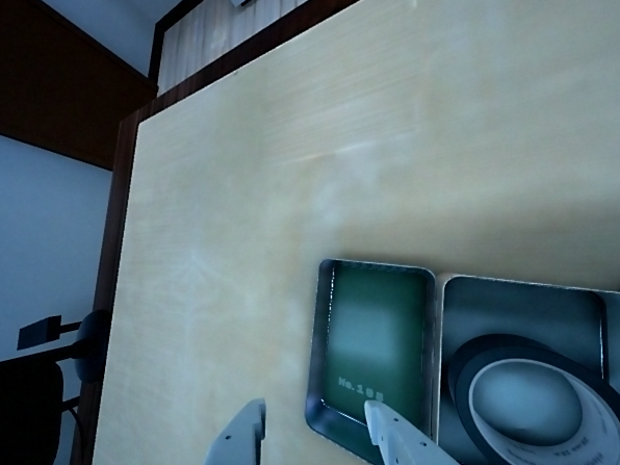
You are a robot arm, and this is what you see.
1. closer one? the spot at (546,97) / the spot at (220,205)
spot at (546,97)
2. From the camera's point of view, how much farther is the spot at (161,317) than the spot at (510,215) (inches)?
5.1
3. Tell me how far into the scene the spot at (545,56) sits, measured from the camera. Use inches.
5.0
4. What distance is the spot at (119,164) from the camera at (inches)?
16.4
